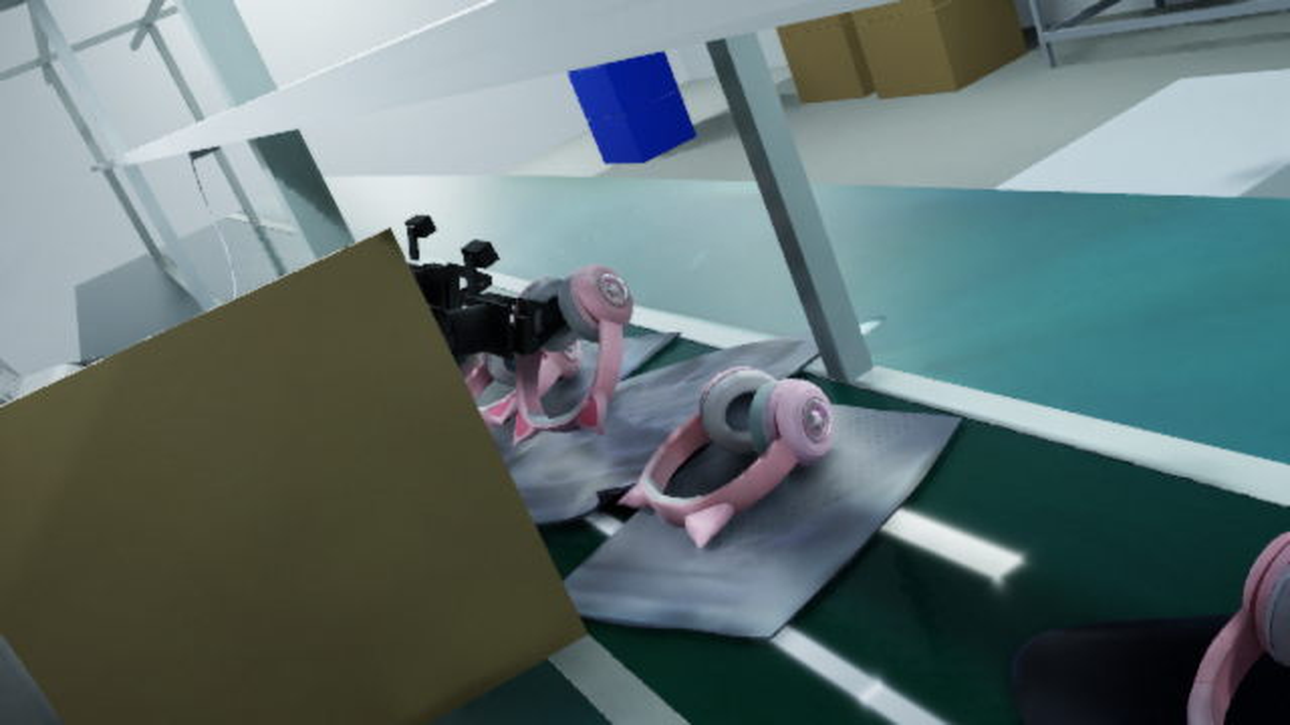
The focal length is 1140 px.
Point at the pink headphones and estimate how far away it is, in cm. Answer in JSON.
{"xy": [595, 295], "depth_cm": 130.6}
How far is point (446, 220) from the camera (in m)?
3.379
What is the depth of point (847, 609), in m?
0.905
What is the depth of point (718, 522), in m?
1.055
